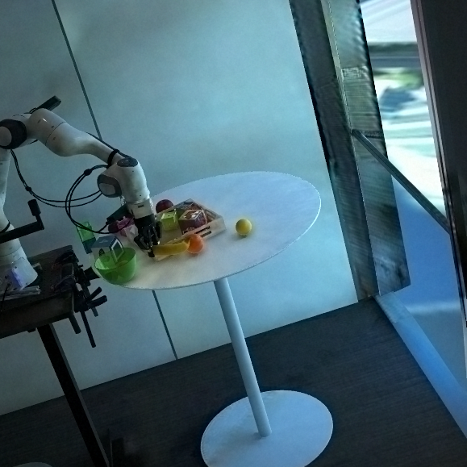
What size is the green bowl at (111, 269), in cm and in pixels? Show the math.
Physical size ≈ 13.7 cm
Edges: (100, 274), (135, 257)
Size in pixels = √((135 - 100)² + (274 - 257)²) = 39 px
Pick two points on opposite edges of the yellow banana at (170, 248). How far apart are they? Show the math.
Physical size ≈ 12.9 cm
Edges: (153, 252), (189, 244)
Size in pixels = √((189 - 153)² + (252 - 244)²) = 37 px
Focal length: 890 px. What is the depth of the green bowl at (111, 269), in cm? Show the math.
Distance = focal length × physical size / size in pixels = 890 × 13.7 / 39 = 312.6 cm
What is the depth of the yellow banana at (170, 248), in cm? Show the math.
Distance = focal length × physical size / size in pixels = 890 × 12.9 / 37 = 310.3 cm
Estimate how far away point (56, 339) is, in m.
3.539
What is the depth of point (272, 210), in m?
3.387
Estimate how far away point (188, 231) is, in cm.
328.7
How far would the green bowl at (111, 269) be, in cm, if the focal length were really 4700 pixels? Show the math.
Distance = focal length × physical size / size in pixels = 4700 × 13.7 / 39 = 1651.0 cm
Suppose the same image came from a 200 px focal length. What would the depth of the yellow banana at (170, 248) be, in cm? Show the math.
Distance = focal length × physical size / size in pixels = 200 × 12.9 / 37 = 69.7 cm
